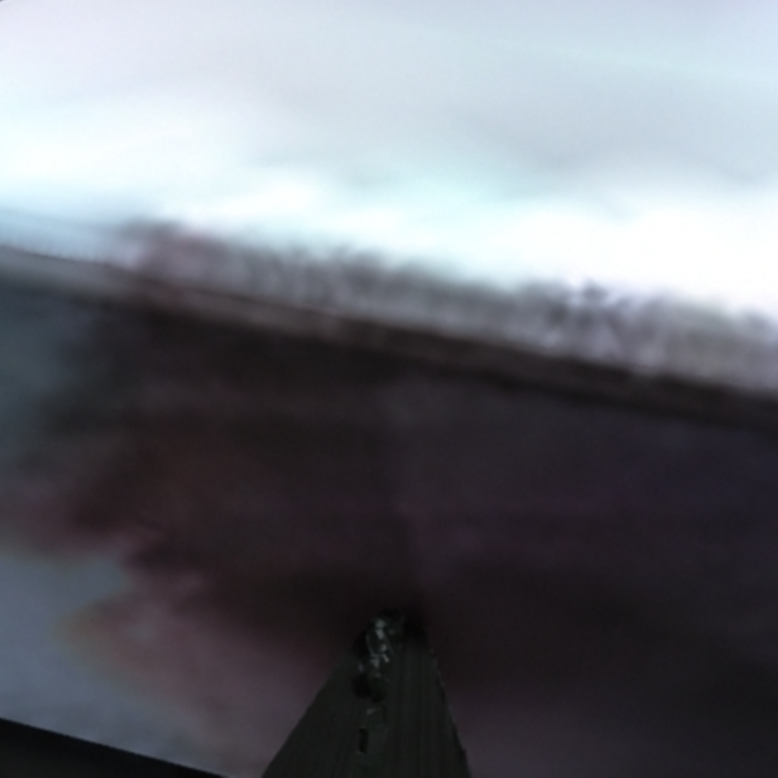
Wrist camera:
How far left or right should I steer the arm to line up with the point at x=288, y=648? (in cm) Count right as positive.

-1.3

Does the end effector need a leftward or rightward shift to align with the point at x=81, y=710?

left

what move, relative to the hand itself, reaches the point at x=360, y=9
(in cm) Count right and down and forward as positive.

-0.6, -6.3, 5.7

